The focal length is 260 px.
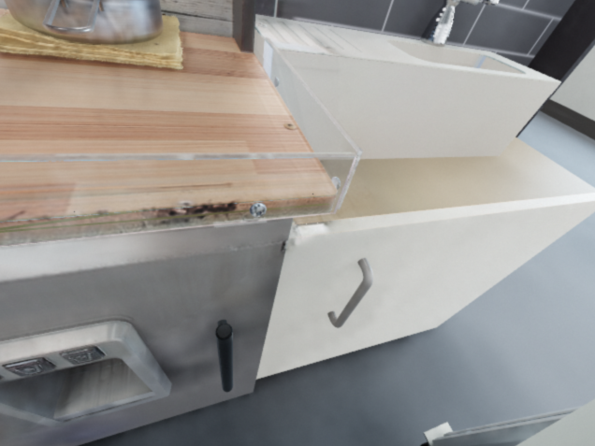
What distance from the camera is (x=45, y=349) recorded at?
0.533 ft

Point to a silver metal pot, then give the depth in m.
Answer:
(137,15), 0.177 m

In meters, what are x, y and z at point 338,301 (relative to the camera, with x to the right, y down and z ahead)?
(0.051, 0.100, 0.327)

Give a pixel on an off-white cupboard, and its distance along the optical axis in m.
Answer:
(360,286), 0.264 m

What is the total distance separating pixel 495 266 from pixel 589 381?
1.866 ft

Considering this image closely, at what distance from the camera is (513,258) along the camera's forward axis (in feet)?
1.356

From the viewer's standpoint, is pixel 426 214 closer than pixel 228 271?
No

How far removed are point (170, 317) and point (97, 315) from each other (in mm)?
46

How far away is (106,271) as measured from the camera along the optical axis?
0.143 m

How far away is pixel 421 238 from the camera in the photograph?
270mm

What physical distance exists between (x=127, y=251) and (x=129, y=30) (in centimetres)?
14.8

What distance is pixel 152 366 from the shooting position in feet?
0.773

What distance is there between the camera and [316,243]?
0.219m

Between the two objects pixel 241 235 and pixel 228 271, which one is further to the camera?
pixel 228 271

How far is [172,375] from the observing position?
11.38 inches

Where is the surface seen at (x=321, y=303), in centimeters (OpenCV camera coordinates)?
(2.9, 9.8, 31.5)

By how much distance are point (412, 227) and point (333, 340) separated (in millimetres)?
292

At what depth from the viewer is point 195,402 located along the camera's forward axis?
1.333 ft

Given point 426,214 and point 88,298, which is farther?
point 426,214

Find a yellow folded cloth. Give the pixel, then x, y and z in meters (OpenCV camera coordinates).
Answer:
(21, 35), at (-0.166, -0.112, 0.162)
